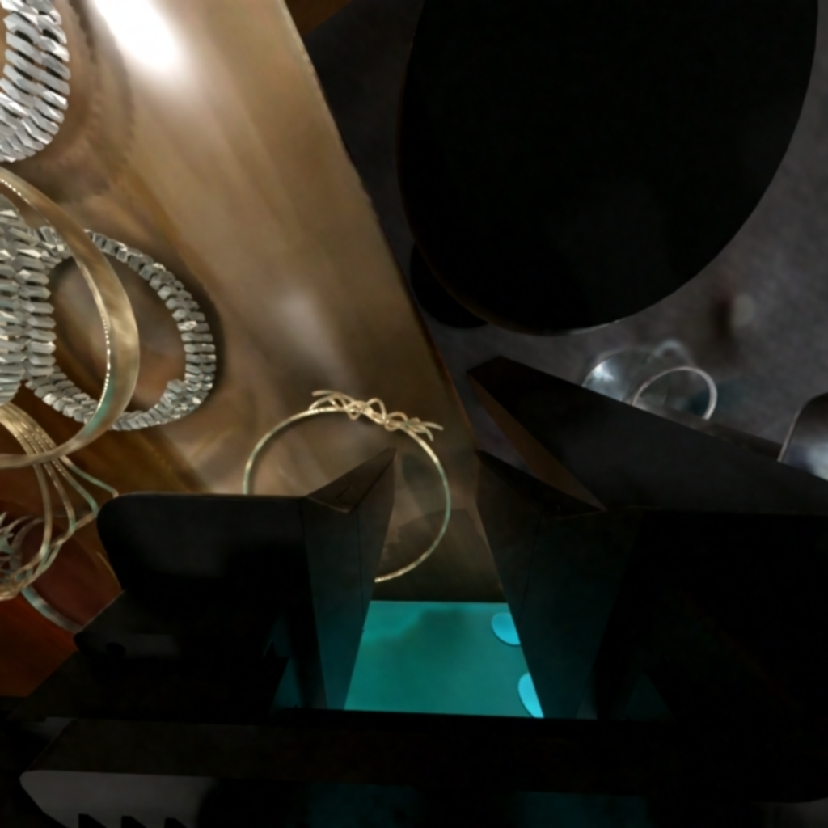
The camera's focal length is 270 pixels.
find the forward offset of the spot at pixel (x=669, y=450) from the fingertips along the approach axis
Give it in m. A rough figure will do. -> The spot at pixel (x=669, y=450) lies ahead of the gripper tips, along the gripper axis, by 0.18 metres.
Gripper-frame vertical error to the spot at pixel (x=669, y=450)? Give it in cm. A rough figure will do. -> The gripper's vertical error to the spot at pixel (x=669, y=450), expressed in its own frame, is 8 centimetres down.
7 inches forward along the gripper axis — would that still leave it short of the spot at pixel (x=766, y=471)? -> no
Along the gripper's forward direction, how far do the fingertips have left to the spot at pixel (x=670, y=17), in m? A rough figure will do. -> The spot at pixel (x=670, y=17) lies ahead of the gripper tips, along the gripper axis, by 0.24 metres.
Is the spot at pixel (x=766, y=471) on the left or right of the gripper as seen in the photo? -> The lateral correction needed for the spot at pixel (x=766, y=471) is to the right.
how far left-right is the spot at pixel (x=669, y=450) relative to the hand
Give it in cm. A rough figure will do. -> Measured left/right from the fingertips, the spot at pixel (x=669, y=450) sits 27 centimetres right.
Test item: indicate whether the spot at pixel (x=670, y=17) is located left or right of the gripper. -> In the photo, the spot at pixel (x=670, y=17) is found to the right of the gripper.
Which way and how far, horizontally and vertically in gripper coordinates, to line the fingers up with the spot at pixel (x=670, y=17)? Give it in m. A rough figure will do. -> To center the spot at pixel (x=670, y=17) on the tool axis, the gripper moves 0.21 metres right and 0.31 metres up.
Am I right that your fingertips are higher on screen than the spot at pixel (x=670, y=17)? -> No.
